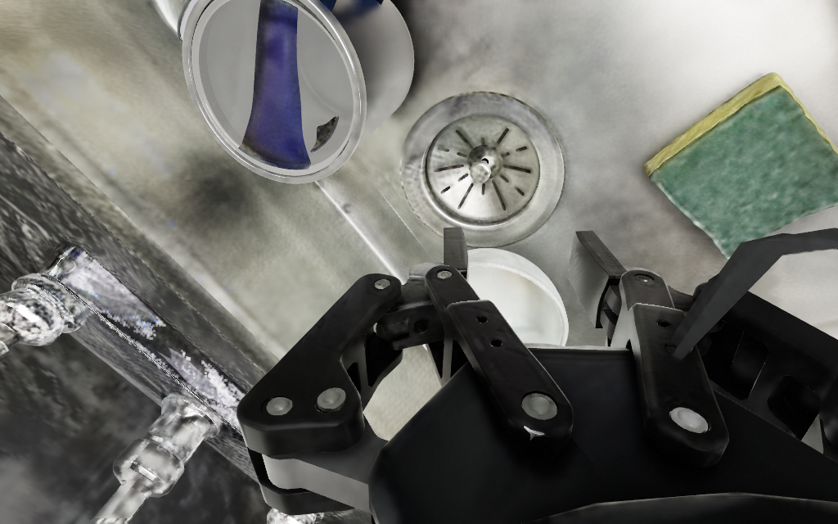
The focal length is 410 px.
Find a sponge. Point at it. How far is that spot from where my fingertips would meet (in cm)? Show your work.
Where the fingertips would meet: at (514, 248), depth ≈ 17.0 cm
Sponge: at (754, 136), depth ≈ 22.9 cm
Ahead = object depth − fingertip depth = 22.9 − 17.0 = 5.9 cm
Right of the fingertips ≈ 14.8 cm
Down from the fingertips ≈ -6.4 cm
Straight-line distance = √(ahead² + right² + down²) = √(5.9² + 14.8² + (-6.4)²) = 17.2 cm
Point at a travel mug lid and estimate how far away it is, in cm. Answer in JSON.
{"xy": [239, 77], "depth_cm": 19.6}
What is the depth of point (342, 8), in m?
0.190
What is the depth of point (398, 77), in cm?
23.7
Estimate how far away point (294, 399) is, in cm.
8.1
